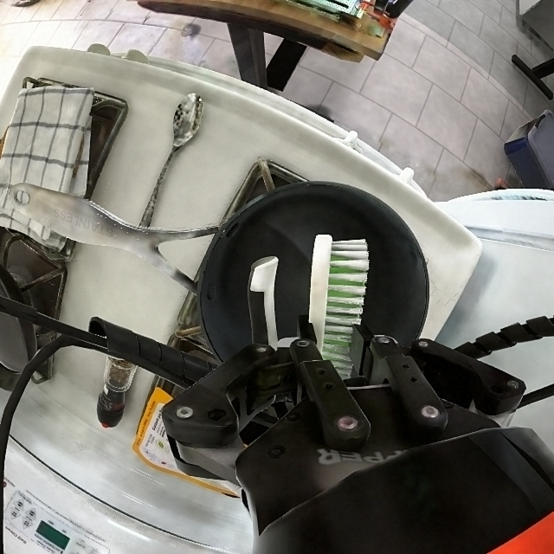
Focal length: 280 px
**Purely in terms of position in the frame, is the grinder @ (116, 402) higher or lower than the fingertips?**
lower

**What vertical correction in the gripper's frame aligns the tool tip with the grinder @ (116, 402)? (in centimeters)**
16cm down

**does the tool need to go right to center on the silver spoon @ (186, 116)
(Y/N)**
N

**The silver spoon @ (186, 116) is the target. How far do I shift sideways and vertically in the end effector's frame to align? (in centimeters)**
13cm left, 18cm up

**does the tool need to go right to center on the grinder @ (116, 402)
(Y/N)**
N

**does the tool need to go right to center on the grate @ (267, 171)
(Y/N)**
N

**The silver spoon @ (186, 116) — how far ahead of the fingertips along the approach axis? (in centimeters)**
14cm

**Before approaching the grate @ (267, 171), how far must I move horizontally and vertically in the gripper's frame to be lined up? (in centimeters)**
4cm left, 11cm up

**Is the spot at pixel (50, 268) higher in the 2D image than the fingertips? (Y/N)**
Y

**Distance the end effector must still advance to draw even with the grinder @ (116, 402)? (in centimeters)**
10cm

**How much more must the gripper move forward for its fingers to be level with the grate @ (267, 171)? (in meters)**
0.11m

